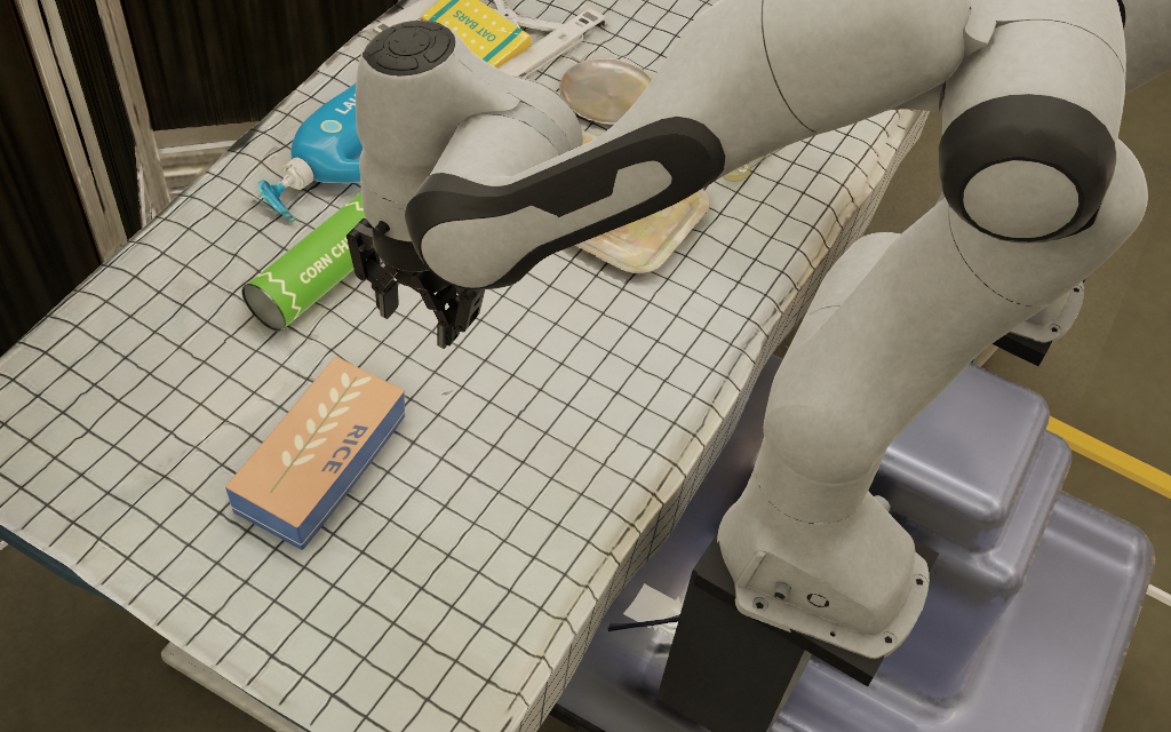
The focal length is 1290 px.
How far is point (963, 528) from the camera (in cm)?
143.8
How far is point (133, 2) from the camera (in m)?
2.23
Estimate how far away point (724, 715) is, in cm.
156.1
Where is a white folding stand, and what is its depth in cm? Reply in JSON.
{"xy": [539, 57], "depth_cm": 183.6}
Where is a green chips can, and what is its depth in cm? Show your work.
Position in the image: (273, 286)
Edge pixels: (298, 242), (333, 286)
Span in pixels = sqrt((333 - 298)^2 + (286 - 242)^2) = 56 px
Physical span: about 6.6 cm
Depth = focal length * physical span / span in pixels = 1290 * 6.6 / 56 = 152.0 cm
